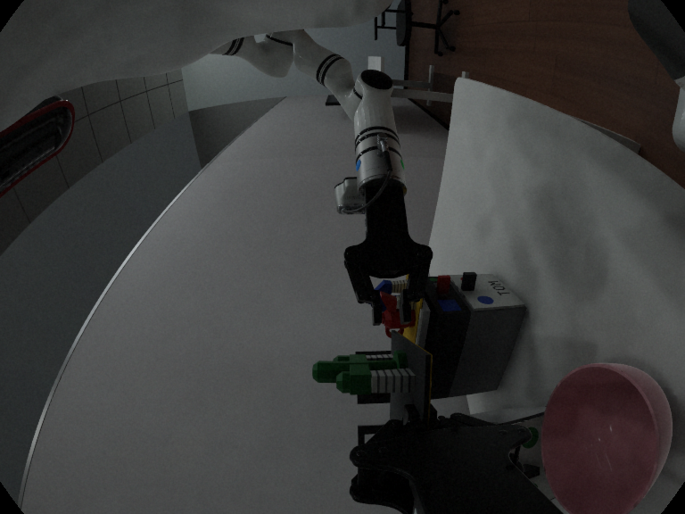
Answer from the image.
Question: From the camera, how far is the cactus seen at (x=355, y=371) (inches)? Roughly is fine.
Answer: around 7 in

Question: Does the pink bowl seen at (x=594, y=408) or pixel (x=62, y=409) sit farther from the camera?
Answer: pixel (x=62, y=409)

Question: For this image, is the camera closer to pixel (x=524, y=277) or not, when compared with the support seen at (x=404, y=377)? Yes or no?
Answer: no

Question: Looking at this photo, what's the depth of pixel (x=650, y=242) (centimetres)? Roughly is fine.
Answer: around 14 cm

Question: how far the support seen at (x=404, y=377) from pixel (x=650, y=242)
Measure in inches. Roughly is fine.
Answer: around 10 in

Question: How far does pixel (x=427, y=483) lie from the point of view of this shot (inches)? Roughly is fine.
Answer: around 3 in

